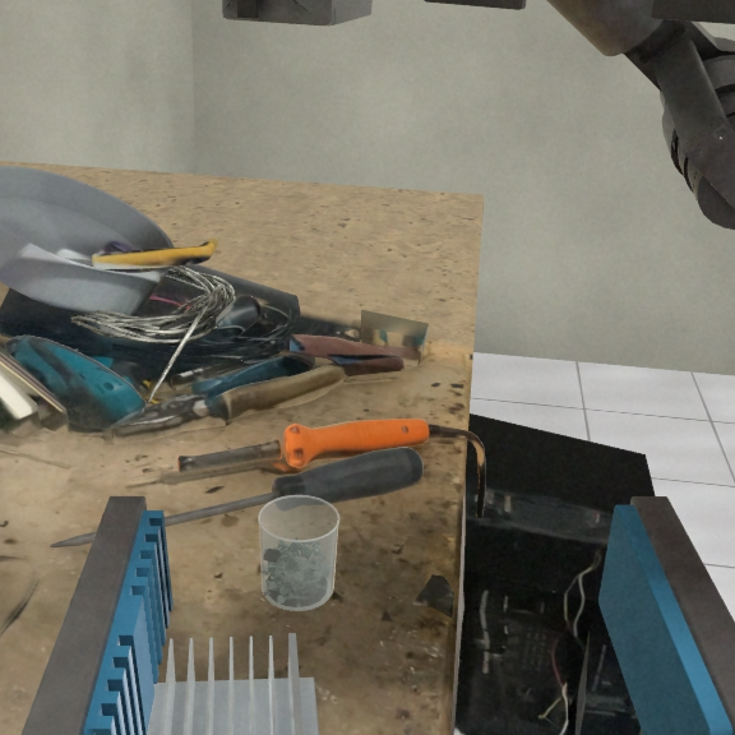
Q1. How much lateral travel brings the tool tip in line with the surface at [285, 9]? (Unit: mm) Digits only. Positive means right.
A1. -27

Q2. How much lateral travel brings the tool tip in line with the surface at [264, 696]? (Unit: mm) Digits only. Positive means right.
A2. -42

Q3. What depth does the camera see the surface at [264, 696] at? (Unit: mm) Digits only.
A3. 477

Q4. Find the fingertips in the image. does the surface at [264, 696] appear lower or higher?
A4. lower

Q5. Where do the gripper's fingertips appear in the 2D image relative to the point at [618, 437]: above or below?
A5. below

